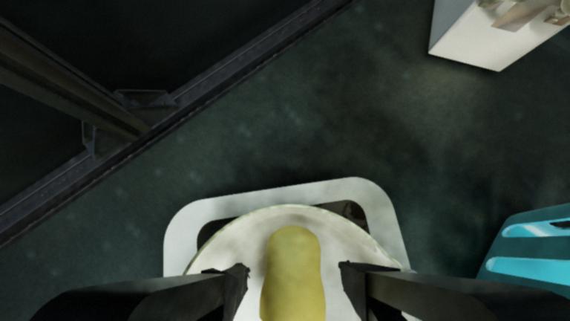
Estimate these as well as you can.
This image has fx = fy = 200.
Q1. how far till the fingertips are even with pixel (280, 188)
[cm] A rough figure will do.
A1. 3 cm

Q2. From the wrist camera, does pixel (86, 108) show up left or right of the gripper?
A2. Left

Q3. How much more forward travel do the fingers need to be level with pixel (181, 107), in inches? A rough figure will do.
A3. 2 in

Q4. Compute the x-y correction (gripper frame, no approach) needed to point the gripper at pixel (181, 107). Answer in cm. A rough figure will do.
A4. Left by 9 cm, then up by 11 cm

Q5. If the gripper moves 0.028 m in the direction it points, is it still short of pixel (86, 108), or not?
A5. No

